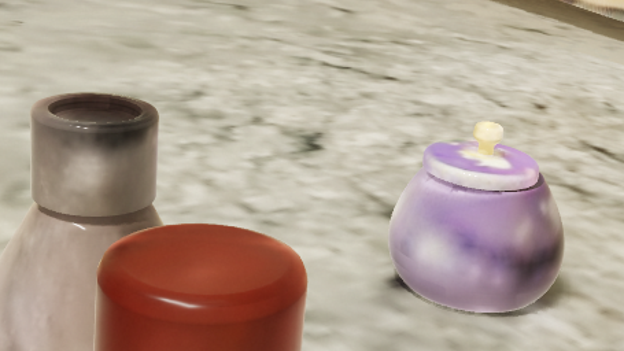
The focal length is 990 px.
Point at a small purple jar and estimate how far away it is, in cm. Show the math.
Location: (491, 252)
Edges: (388, 236), (564, 244)
Apparent span = √((564 - 388)² + (244 - 236)²) = 176 px
Actual span ≈ 9.1 cm
Distance from the camera = focal length × actual span / apparent span = 990 × 9.1 / 176 = 51.2 cm
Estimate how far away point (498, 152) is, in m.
0.52
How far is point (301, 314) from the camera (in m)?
0.17
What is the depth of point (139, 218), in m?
0.27
